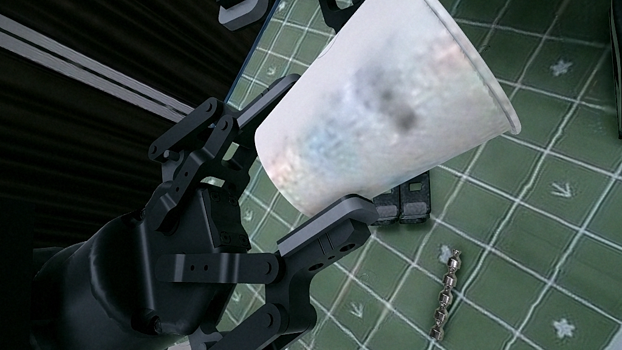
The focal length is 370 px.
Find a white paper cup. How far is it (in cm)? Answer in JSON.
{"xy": [321, 133], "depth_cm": 13.0}
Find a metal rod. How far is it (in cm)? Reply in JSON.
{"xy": [451, 278], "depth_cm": 32.7}
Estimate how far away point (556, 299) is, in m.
0.289
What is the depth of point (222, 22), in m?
0.147
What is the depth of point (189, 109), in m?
0.893
